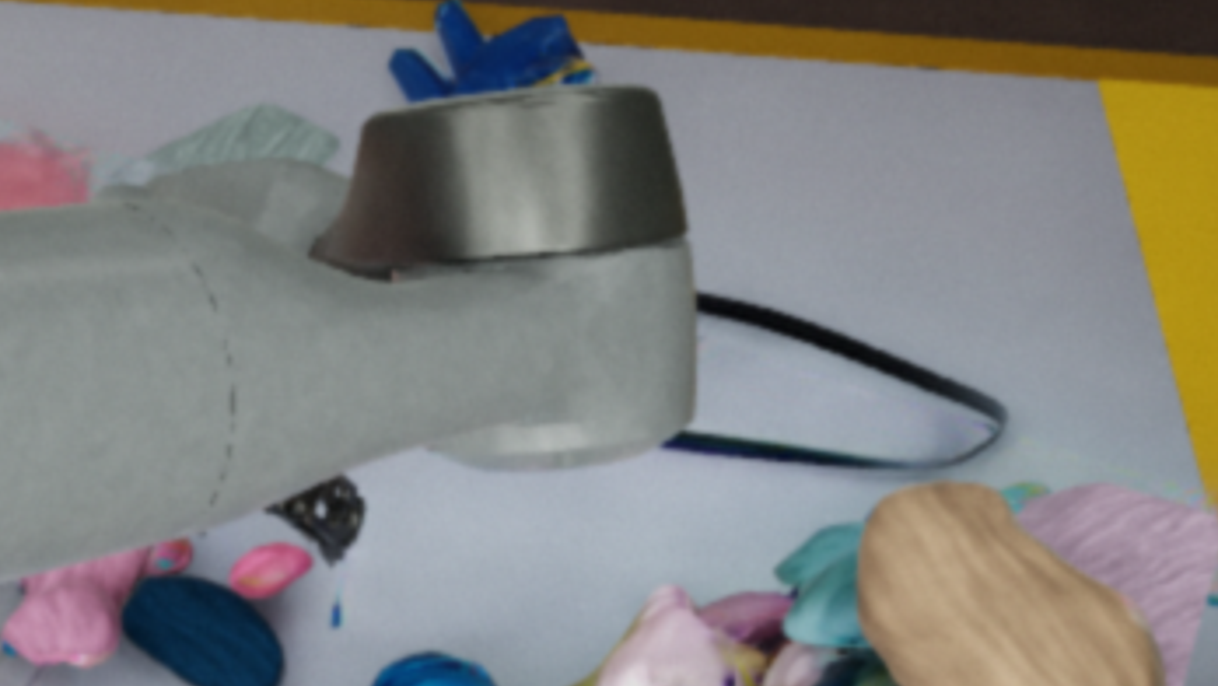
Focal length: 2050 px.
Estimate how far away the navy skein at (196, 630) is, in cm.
130.8
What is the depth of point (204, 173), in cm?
81.6
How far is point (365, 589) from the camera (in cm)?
129.0
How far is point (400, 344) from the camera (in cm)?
52.8
